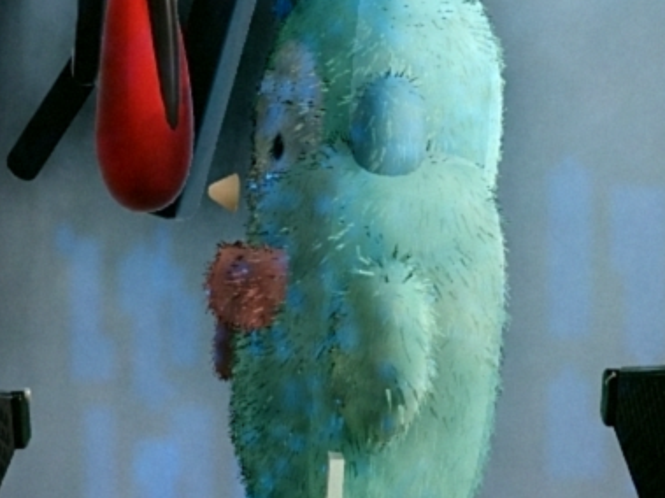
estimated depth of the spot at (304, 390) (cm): 10.2
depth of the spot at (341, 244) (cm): 10.1
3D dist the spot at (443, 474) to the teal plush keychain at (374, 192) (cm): 3.6
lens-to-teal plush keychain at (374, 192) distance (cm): 10.3
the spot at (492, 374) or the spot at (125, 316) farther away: spot at (125, 316)
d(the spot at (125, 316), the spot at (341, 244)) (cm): 10.5
